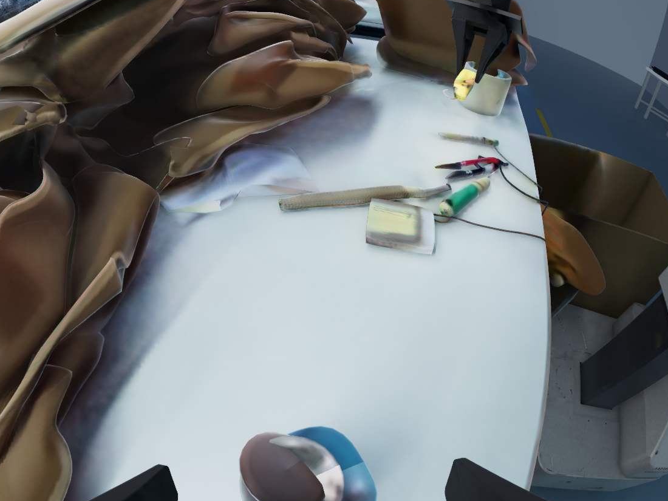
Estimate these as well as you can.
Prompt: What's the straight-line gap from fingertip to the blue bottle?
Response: About 1.3 inches.

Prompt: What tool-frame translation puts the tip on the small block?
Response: 3.3 inches to the right, then 2.1 inches up, then 10.5 inches forward.

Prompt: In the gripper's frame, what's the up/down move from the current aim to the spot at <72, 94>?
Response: 7.3 inches up.

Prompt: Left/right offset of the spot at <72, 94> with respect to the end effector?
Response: 9.3 inches to the left.

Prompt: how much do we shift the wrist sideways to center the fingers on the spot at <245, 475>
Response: 0.8 inches to the left.

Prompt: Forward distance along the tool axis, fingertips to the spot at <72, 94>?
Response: About 8.0 inches.

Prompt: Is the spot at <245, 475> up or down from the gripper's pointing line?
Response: Down.

